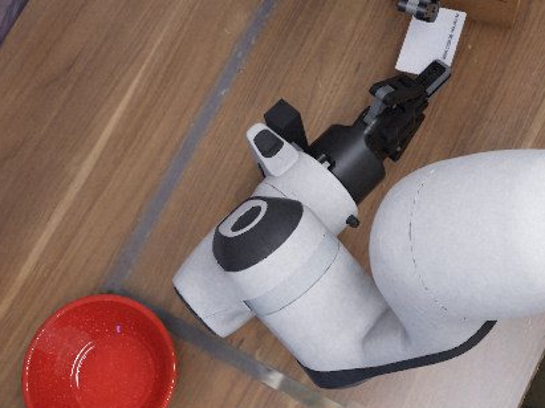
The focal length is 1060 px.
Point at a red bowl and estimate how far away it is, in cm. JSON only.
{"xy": [116, 347], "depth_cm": 117.7}
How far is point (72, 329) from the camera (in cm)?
116.0
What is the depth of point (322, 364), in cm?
90.5
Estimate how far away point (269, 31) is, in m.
1.276
